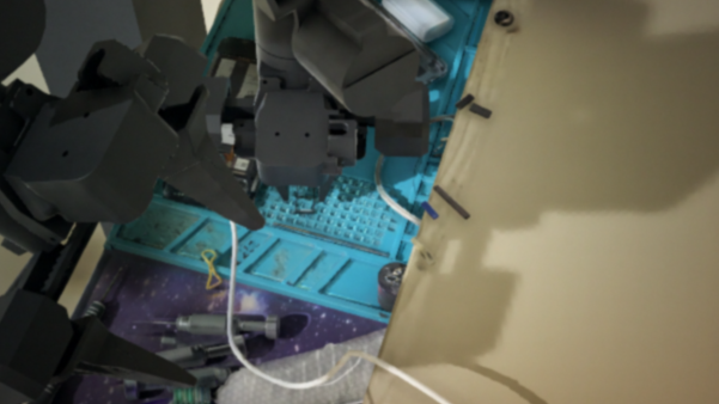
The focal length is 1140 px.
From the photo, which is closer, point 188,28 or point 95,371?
point 95,371

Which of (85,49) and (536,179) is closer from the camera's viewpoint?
(536,179)

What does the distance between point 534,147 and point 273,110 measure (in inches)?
7.20

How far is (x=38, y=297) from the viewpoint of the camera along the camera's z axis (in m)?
0.472

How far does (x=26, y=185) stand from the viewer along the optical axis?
46.2cm

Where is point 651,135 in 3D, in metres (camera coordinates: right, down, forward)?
(0.178, -0.041, 0.696)

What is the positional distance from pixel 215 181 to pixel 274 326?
0.287 meters

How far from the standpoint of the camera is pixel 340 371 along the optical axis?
2.666 feet

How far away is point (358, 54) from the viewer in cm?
67.6

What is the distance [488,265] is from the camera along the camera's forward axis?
25.51 inches

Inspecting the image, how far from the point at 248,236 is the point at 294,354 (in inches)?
4.20

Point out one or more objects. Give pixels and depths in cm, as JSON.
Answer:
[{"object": "white dispensing bottle", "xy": [436, 24], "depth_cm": 97.0}, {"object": "white cable", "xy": [231, 323], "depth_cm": 70.6}]

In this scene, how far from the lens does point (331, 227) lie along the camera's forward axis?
88.7 cm

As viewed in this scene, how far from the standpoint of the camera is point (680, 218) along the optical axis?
66.4 centimetres

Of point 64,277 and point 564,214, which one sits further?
point 564,214

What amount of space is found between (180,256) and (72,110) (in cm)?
40.1

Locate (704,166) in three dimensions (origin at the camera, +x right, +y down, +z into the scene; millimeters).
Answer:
(207, -21, 683)

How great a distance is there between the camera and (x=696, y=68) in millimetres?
723
